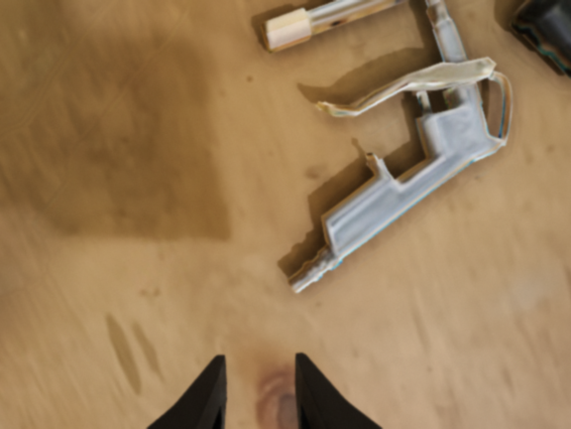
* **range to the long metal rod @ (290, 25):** 14.4cm
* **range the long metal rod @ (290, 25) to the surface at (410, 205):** 9.4cm
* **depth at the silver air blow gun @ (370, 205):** 15.1cm
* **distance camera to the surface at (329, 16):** 14.6cm
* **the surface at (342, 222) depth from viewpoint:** 15.1cm
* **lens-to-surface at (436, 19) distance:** 14.9cm
